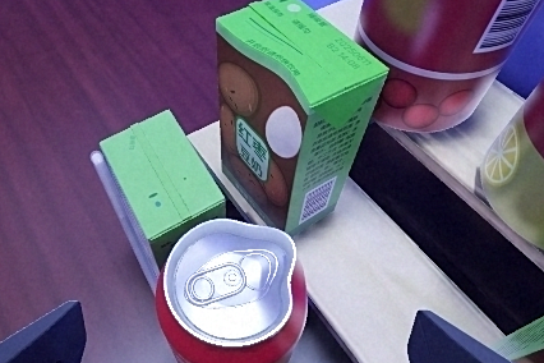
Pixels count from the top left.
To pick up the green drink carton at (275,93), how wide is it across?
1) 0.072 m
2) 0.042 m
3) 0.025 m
1
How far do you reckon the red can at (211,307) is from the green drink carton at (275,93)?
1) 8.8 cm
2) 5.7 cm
1
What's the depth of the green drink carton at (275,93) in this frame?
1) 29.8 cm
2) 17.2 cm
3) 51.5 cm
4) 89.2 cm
2
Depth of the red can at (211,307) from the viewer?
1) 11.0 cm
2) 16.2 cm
2
